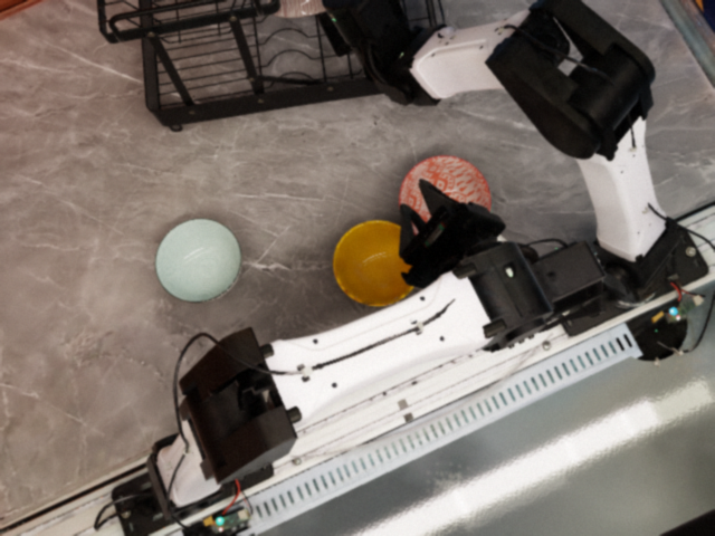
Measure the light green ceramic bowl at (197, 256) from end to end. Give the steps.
Physical span ≈ 11.2 cm
Edge pixels: (155, 260), (242, 260)
Span in the image = 242 - 155 = 87 px
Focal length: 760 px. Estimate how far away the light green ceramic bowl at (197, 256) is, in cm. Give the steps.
Depth = focal length × physical span / span in the image = 760 × 11.2 / 87 = 97.8 cm
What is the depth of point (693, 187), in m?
1.01
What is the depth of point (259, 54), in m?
1.11
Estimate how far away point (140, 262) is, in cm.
104.7
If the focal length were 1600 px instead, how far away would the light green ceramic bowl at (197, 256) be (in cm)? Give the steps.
Depth = focal length × physical span / span in the image = 1600 × 11.2 / 87 = 206.0 cm
